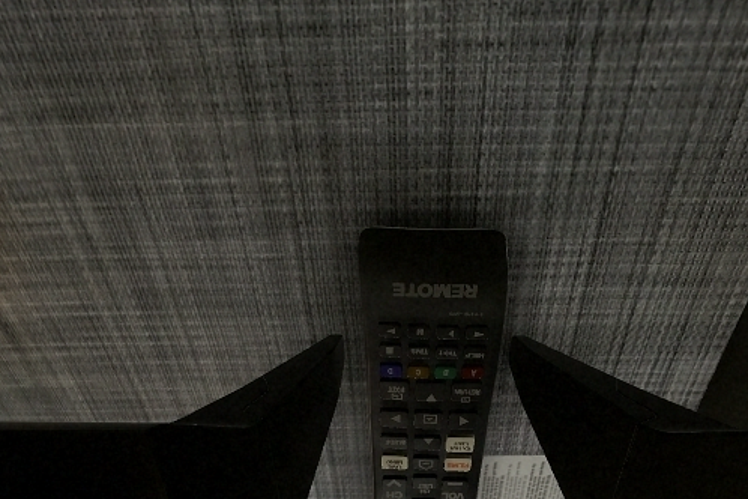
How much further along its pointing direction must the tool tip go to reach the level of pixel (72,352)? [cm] 0.9 cm
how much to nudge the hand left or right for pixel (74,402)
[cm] 14.3 cm left
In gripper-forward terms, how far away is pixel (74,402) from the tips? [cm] 1.0 cm
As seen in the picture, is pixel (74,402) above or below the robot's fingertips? below
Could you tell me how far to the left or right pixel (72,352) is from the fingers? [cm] 13.4 cm left
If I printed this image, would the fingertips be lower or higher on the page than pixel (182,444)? higher
